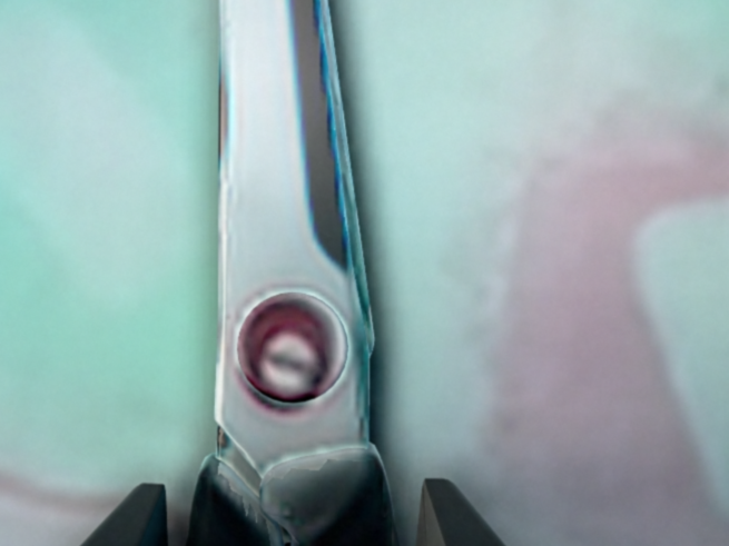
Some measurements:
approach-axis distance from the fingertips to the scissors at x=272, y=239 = 1.1cm.
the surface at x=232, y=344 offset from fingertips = Left: 0.7cm; up: 2.1cm; forward: 0.6cm.
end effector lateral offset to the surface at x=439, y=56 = Right: 1.7cm.
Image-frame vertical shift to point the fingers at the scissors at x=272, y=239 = Up.
